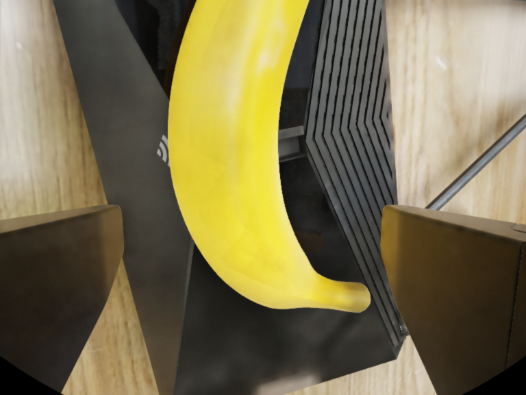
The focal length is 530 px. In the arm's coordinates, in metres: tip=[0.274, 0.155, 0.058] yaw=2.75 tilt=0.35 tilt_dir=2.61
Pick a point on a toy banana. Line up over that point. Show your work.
Toy banana: at (206, 164)
Where the gripper would land: (186, 161)
Gap right in the picture ≈ 0.005 m
Gap up in the picture ≈ 0.000 m
Picture right, in the arm's axes = (cos(yaw), sin(yaw)) = (cos(2.75), sin(2.75)) = (-0.924, 0.382)
Picture up, in the arm's axes = (-sin(yaw), cos(yaw)) = (-0.382, -0.924)
Move = gap right × picture right + gap up × picture up = 0.005 × (-0.924, 0.382) + 0.000 × (-0.382, -0.924) = (-0.005, 0.002) m
Goal = tip + move = (0.274, 0.155) + (-0.005, 0.002) = (0.269, 0.157) m
Distance to move = √((-0.005)² + 0.002²) = 0.005 m
Lined up before moving (within 0.02 m)? 0.005 < 0.02, so yes
